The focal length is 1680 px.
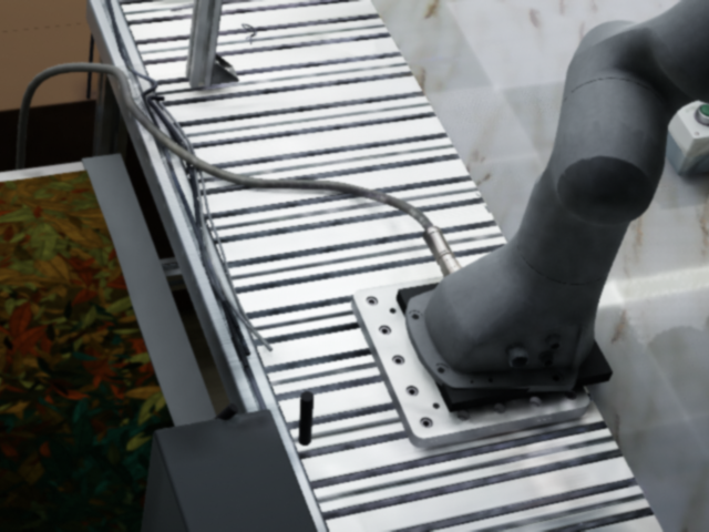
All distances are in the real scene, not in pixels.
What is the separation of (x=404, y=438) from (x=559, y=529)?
19.6cm

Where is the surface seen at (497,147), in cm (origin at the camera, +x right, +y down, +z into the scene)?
(18.8, -15.5, 220.9)

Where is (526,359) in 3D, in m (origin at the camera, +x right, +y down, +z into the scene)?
(0.191, 0.104, 1.869)

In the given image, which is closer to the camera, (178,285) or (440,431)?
(440,431)

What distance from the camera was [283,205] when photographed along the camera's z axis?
2.089 metres

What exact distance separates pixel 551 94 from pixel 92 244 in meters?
0.661

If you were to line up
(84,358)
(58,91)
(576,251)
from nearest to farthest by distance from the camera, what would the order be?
(576,251)
(84,358)
(58,91)

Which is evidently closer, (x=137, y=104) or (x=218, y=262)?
(x=218, y=262)

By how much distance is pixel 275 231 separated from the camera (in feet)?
6.729

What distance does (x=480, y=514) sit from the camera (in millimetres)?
1829

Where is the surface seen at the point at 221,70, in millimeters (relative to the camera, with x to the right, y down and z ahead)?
(-173, -254, 2187)

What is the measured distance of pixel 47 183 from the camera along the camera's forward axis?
215.8 cm

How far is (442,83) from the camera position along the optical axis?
2.277 metres

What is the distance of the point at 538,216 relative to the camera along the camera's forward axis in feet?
5.877

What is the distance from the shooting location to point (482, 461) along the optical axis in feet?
6.119

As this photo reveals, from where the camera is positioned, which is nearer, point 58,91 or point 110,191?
point 110,191

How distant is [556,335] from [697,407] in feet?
0.721

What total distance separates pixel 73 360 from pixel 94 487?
17.6 centimetres

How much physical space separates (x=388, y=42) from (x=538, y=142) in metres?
0.259

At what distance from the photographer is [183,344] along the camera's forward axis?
203.0 centimetres

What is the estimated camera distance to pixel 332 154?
7.059 ft

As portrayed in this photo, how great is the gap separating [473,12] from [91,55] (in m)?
0.547

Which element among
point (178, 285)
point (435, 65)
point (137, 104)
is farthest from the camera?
point (178, 285)
